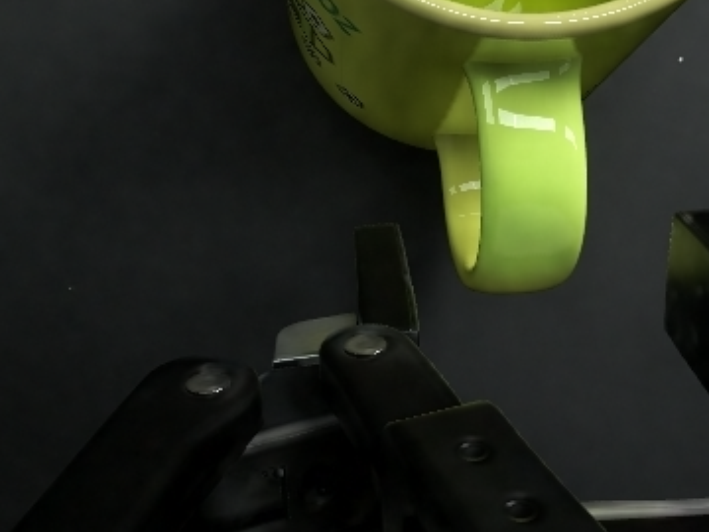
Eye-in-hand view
Quick check: how far is pixel (296, 60) from pixel (243, 44)? Measure in inches. Answer in JSON.
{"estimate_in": 0.5}
depth of pixel (318, 251)
Measure in inches. Answer in JSON.
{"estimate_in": 9.6}
How far away from the viewer does pixel (258, 266) sit? Measure in inches. Answer in JSON.
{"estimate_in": 9.6}
